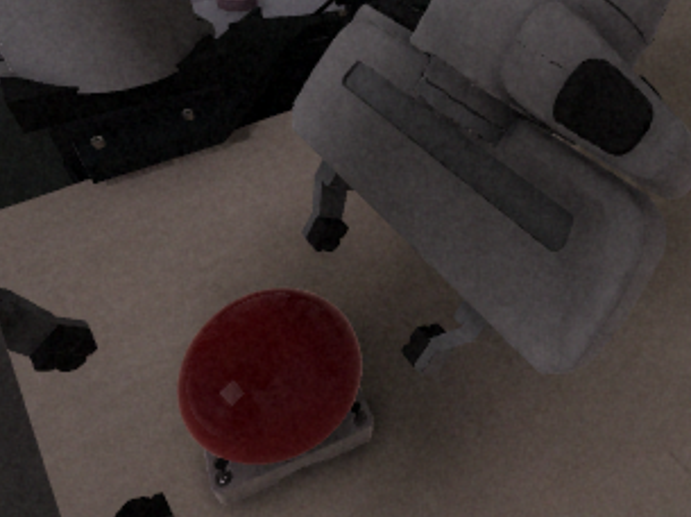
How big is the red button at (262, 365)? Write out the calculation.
Actual span ≈ 9.0 cm
Opposite edges: (233, 299), (307, 464)
Span in pixels = sqrt((307 - 233)^2 + (464 - 299)^2) = 181 px
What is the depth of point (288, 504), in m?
0.235
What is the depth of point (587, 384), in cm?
29.4
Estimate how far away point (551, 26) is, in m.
0.158
